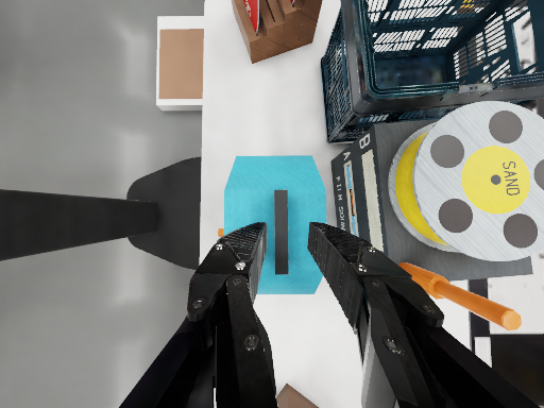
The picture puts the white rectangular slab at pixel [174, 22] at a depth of 110.5 cm.
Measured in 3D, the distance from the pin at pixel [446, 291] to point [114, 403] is 196.7 cm.
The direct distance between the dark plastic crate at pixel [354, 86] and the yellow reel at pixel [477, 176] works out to 18.8 cm.
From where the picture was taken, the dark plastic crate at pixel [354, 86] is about 24.5 cm away.
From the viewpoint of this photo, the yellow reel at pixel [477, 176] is 17.2 cm away.
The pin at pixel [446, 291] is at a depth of 15.1 cm.
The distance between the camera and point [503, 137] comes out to 17.4 cm.
